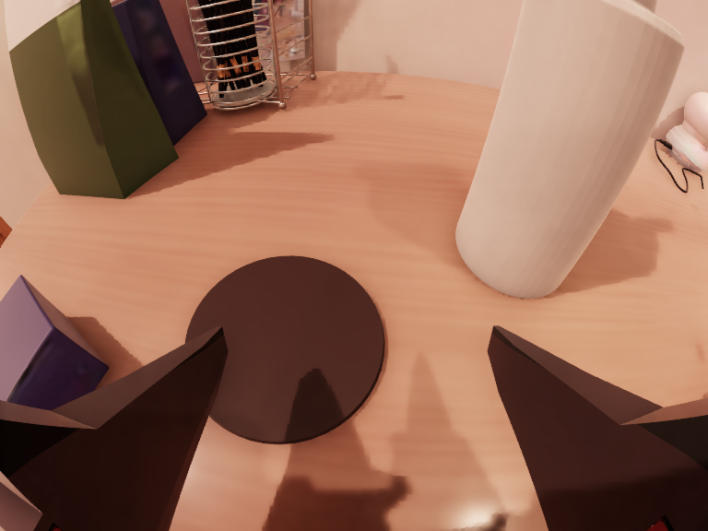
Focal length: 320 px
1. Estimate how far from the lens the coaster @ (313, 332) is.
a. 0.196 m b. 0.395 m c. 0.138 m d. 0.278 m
c
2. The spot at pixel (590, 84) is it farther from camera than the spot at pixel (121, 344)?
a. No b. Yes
a
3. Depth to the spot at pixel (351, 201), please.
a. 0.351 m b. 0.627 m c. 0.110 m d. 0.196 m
d
